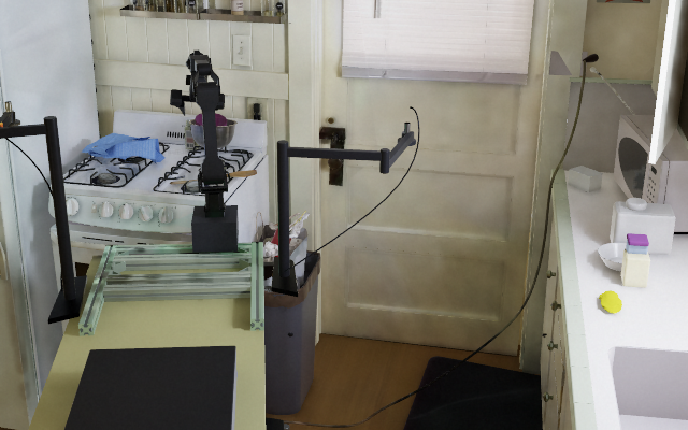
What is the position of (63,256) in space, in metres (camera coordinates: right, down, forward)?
(-0.789, 0.117, 2.641)

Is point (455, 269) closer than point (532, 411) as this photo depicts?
No

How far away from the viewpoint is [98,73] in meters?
3.671

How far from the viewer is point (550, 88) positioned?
3343 mm

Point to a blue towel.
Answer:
[119, 148]

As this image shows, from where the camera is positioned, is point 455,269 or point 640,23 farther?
point 455,269

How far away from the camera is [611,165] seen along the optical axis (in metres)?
3.410

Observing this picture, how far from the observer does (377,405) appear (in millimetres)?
3615

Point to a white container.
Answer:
(656, 231)

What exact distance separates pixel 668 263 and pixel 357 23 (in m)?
1.464

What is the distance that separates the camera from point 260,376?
237.6 centimetres

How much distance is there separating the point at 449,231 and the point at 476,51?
75.5 cm

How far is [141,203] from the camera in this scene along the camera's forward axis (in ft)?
10.291

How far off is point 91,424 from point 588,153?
2100 millimetres

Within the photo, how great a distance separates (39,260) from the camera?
10.975ft

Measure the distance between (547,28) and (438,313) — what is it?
128.6 cm

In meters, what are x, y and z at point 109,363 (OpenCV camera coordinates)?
(-0.566, 0.359, 2.257)

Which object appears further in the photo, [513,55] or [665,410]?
[513,55]

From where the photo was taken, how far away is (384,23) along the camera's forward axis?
348.4 centimetres
